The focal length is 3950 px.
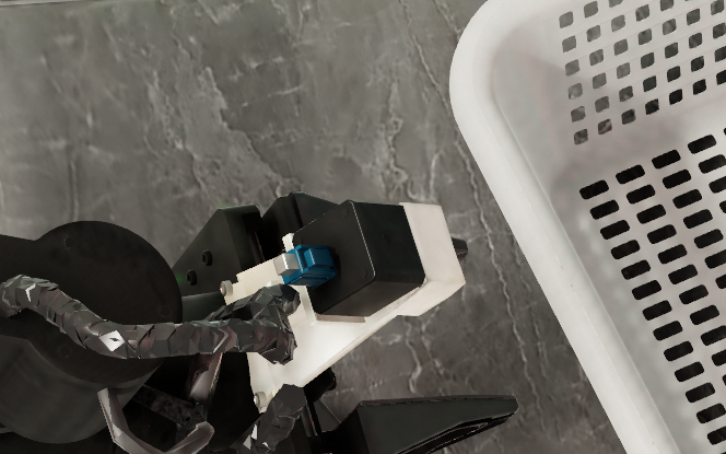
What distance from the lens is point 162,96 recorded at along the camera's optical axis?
62.99 inches

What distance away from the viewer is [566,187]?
1571mm

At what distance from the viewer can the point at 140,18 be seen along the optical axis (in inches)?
63.59

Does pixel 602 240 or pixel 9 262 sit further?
pixel 602 240

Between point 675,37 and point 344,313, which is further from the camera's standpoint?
point 675,37

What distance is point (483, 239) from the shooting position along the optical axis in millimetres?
1571

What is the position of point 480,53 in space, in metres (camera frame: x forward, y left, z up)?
(1.485, -0.044, 0.065)

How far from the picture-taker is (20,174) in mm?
1587

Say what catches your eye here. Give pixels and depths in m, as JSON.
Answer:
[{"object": "white plastic basket", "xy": [664, 432], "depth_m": 1.420}]

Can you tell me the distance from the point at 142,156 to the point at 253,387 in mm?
242

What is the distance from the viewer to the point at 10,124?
5.236 ft

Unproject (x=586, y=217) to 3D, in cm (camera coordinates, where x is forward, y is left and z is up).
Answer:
(156.6, -8.9, 0.4)

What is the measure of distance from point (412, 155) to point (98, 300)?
1.083 ft

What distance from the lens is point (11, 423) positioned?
1.310 m

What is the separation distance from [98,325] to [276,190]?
0.375 m

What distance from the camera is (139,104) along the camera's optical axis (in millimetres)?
1599

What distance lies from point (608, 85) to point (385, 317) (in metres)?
0.250

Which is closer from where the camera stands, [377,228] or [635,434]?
[377,228]
